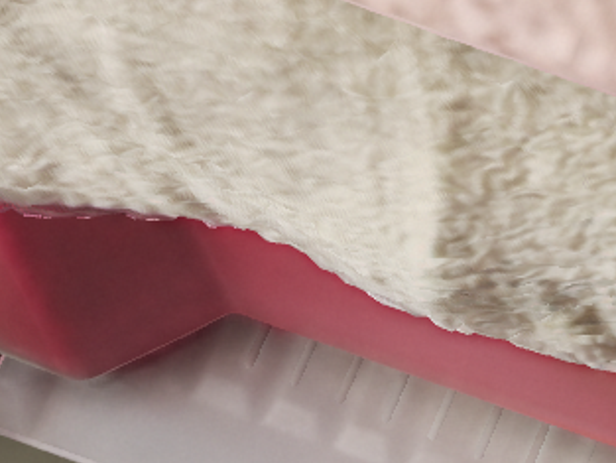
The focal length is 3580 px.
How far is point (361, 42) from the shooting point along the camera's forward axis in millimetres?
506

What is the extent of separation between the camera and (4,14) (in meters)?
0.528

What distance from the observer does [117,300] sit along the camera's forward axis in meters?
0.824

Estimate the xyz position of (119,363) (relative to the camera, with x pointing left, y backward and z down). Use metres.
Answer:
(0.046, -0.866, 0.032)

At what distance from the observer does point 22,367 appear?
0.881 m

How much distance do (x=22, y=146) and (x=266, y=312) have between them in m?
0.291

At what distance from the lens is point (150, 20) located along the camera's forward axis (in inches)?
20.28

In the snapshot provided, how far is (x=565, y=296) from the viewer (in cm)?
53.7

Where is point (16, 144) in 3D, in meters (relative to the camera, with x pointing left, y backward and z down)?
(0.046, -0.569, -0.014)

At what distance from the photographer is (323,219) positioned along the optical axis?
537 mm

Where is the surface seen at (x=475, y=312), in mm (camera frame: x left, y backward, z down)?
(-26, -553, 12)

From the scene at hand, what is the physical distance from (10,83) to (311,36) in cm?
6.1

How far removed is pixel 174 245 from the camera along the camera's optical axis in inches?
31.70

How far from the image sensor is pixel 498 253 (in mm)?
527

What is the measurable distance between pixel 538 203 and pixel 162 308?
0.336m
